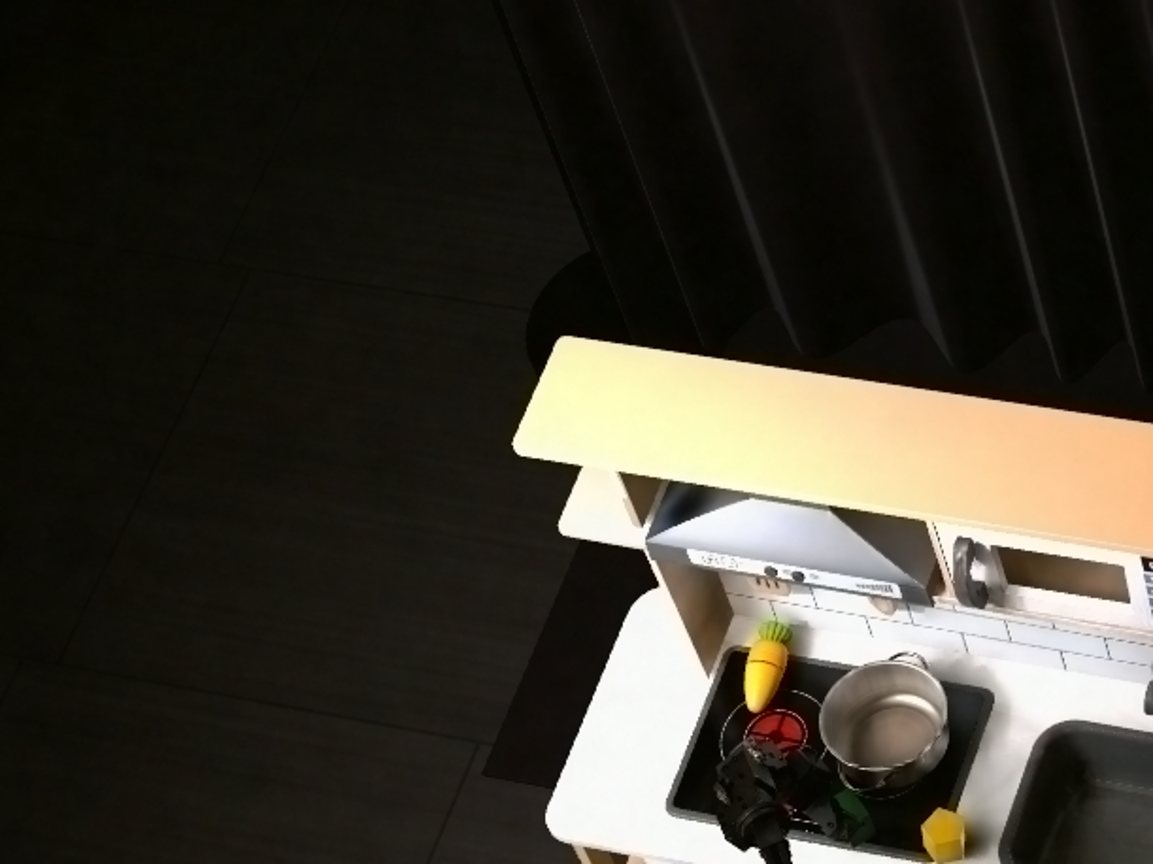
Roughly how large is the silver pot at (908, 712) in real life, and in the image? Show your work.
Actual size ≈ 12.6 cm
Opposite edges: (859, 666), (915, 782)
Size in the image = √((915 - 859)² + (782 - 666)²) = 129 px
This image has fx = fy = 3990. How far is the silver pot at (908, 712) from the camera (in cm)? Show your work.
Distance = focal length × actual size / size in the image = 3990 × 12.6 / 129 = 389.7 cm
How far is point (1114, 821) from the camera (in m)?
3.765
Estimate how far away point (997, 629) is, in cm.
376.7
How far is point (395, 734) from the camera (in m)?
4.581
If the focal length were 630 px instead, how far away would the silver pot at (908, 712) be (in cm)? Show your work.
Distance = focal length × actual size / size in the image = 630 × 12.6 / 129 = 61.5 cm
